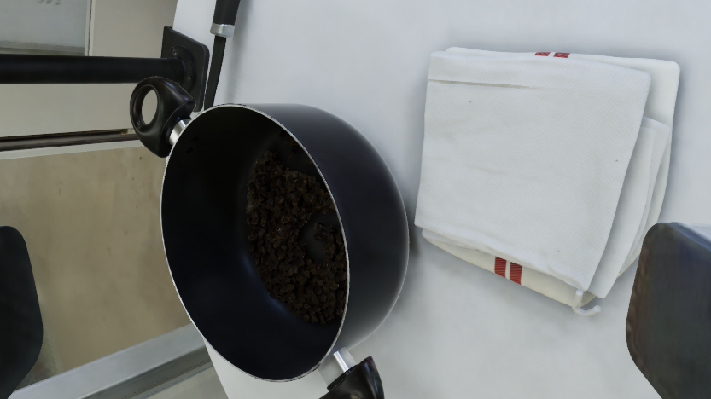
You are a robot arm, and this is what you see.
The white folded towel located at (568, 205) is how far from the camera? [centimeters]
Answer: The depth is 37.6 cm.
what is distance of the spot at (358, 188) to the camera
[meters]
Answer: Roughly 0.425 m from the viewpoint.
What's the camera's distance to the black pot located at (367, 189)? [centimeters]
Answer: 43.3 cm or so.
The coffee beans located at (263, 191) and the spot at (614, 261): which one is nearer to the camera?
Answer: Going with the spot at (614, 261).
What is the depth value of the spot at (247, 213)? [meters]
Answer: Maybe 0.608 m.
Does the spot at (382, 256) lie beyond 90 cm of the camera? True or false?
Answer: false
